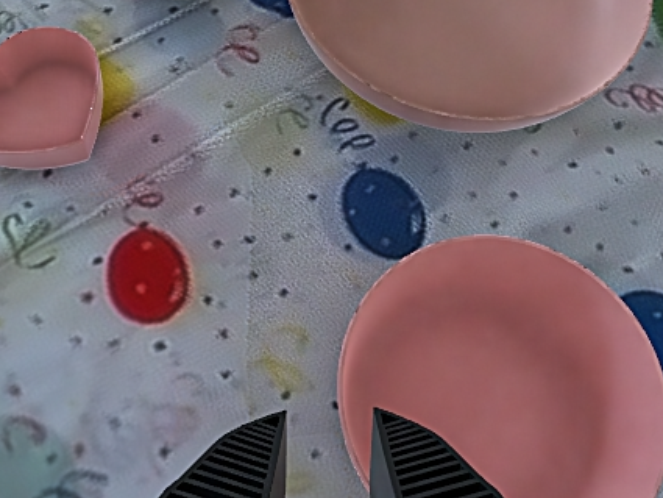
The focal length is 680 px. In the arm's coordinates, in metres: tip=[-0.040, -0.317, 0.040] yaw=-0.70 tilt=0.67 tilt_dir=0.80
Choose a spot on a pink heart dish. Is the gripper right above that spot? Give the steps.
Pink heart dish: pixel (50, 67)
Where the gripper would land: (313, 474)
Gap right in the image: about -0.125 m
Gap up in the image: about 0.178 m
Image right, in the arm's axes = (cos(yaw), sin(yaw)) = (cos(-0.70), sin(-0.70)) = (0.765, -0.644)
Image up, in the arm's axes = (-sin(yaw), cos(yaw)) = (0.644, 0.765)
Move = gap right * image right + gap up * image up = -0.125 * (0.765, -0.644) + 0.178 * (0.644, 0.765) = (0.019, 0.217) m
Goal = tip + move = (-0.040, -0.317) + (0.019, 0.217) = (-0.021, -0.100) m
Distance to move = sqrt(0.019^2 + 0.217^2) = 0.218 m
Lined up (within 0.02 m)? 0.218 >= 0.02, so no
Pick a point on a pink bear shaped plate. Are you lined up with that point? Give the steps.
Pink bear shaped plate: pixel (537, 7)
Where the gripper would land: (313, 474)
Gap right in the image: about 0.113 m
Gap up in the image: about 0.226 m
Image right, in the arm's axes = (cos(yaw), sin(yaw)) = (cos(-0.70), sin(-0.70)) = (0.765, -0.644)
Image up, in the arm's axes = (-sin(yaw), cos(yaw)) = (0.644, 0.765)
Move = gap right * image right + gap up * image up = 0.113 * (0.765, -0.644) + 0.226 * (0.644, 0.765) = (0.232, 0.100) m
Goal = tip + move = (-0.040, -0.317) + (0.232, 0.100) = (0.192, -0.217) m
Distance to move = sqrt(0.232^2 + 0.100^2) = 0.253 m
Lined up (within 0.02 m)? 0.253 >= 0.02, so no
